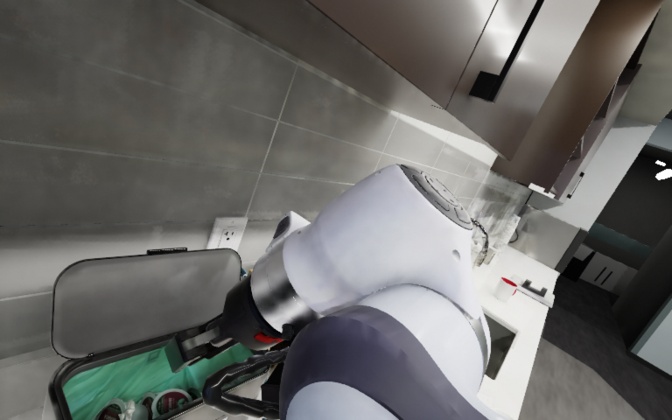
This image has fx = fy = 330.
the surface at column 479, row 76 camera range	363 mm
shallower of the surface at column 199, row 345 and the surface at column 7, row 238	the surface at column 199, row 345
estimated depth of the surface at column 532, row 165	1787 mm
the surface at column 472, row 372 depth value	191 mm
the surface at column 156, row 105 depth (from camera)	441 mm
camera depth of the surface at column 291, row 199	736 mm
